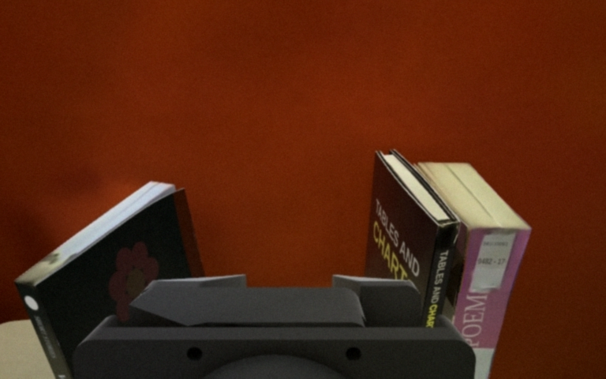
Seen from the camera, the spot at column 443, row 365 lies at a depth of 3.7 in.
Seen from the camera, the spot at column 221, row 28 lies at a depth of 13.7 in.
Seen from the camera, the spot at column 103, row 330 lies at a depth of 3.9 in.
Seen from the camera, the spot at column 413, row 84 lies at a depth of 15.6 in.
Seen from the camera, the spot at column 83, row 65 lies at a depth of 13.7 in.
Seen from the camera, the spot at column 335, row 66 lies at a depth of 14.9 in.
